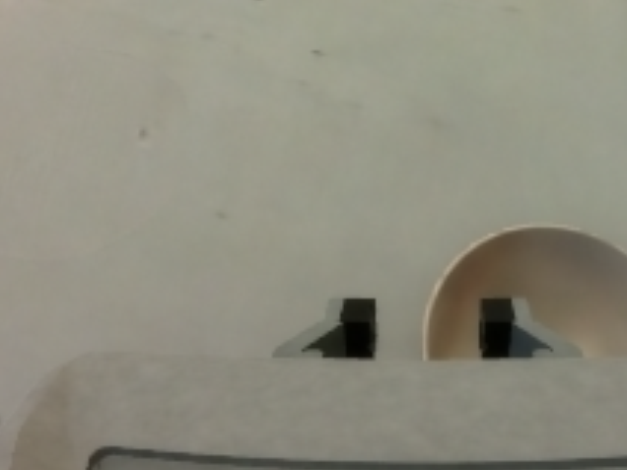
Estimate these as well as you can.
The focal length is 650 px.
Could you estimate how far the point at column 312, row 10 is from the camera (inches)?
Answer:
15.9 in
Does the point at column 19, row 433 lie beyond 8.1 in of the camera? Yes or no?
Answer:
no
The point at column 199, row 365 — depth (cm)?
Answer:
15.8 cm
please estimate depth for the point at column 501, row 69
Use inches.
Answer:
15.3 in
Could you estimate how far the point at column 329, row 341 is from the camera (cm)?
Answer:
18.6 cm
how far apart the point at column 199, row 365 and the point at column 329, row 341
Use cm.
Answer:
4.3 cm
